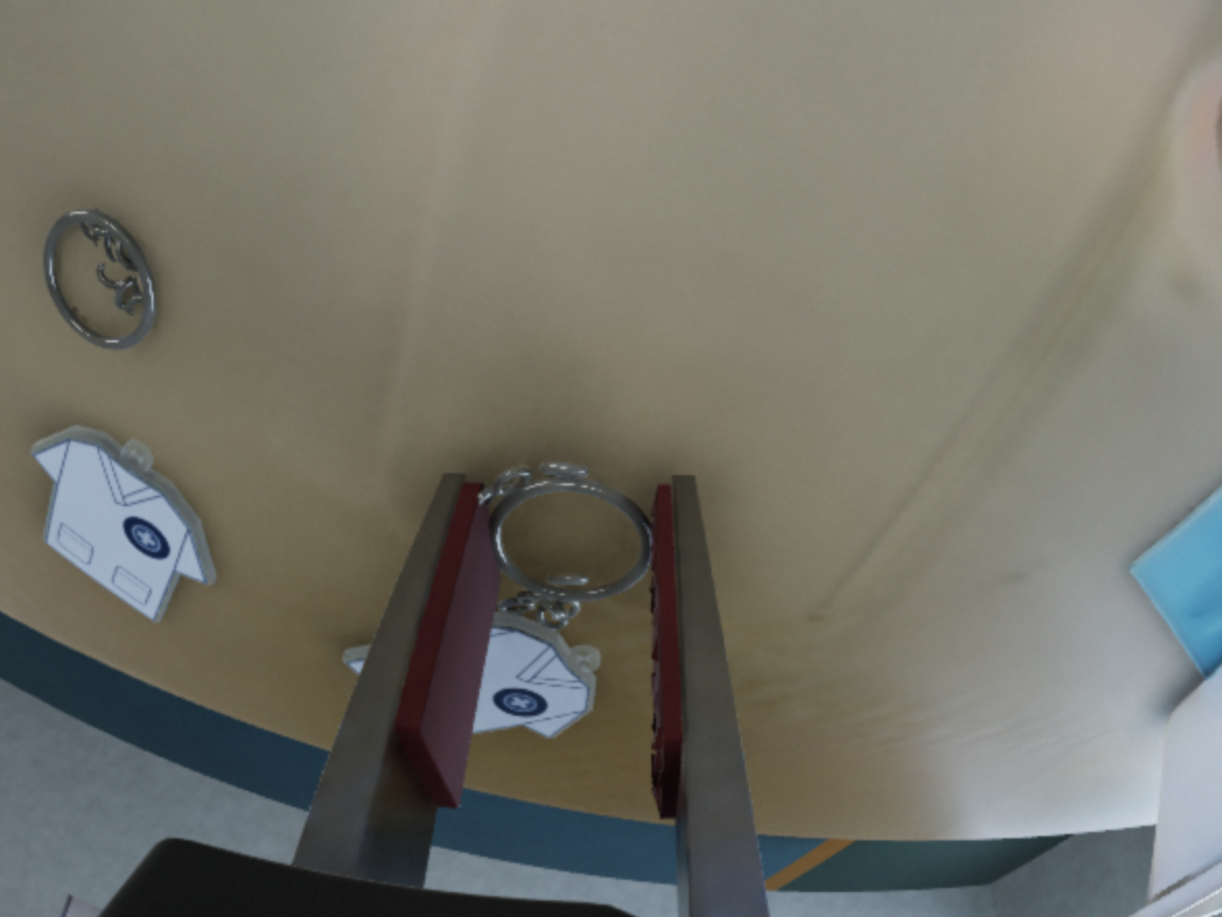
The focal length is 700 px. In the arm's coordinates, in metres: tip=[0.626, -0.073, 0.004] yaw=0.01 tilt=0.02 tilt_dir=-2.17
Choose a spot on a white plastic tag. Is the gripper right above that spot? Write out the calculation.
White plastic tag: at (94, 492)
Where the gripper would land: (575, 492)
Error right in the image ≈ -0.104 m
Error up in the image ≈ -0.001 m
Image right, in the arm's axes = (cos(yaw), sin(yaw)) = (cos(0.01), sin(0.01)) = (1.000, 0.010)
Image up, in the arm's axes = (-sin(yaw), cos(yaw)) = (-0.010, 1.000)
Move = error right · image right + error up · image up = -0.104 · (1.000, 0.010) + (-0.001) · (-0.010, 1.000) = (-0.104, -0.002) m
Target = tip + move = (0.626, -0.073) + (-0.104, -0.002) = (0.522, -0.075) m
Length of the move = √((-0.104)² + (-0.002)²) = 0.104 m
Lined up (within 0.02 m)? 0.104 ≥ 0.02, so no
